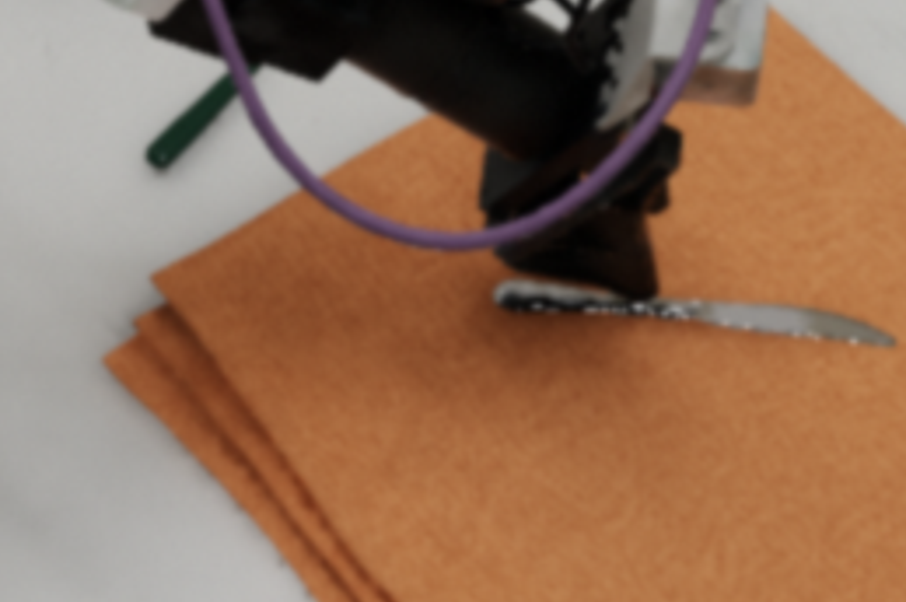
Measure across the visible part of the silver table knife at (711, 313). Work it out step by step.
Physical span ≈ 18.1 cm
Endpoints: (493, 294), (881, 329)
Span in pixels = √((881 - 493)² + (329 - 294)²) = 390 px
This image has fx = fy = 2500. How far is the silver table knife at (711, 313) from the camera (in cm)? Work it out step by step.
Depth = focal length × physical span / span in pixels = 2500 × 18.1 / 390 = 116.0 cm
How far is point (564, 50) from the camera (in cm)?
101.1
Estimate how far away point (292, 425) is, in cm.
113.4
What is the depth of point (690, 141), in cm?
123.0
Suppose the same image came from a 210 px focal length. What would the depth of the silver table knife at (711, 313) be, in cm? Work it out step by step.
Depth = focal length × physical span / span in pixels = 210 × 18.1 / 390 = 9.7 cm
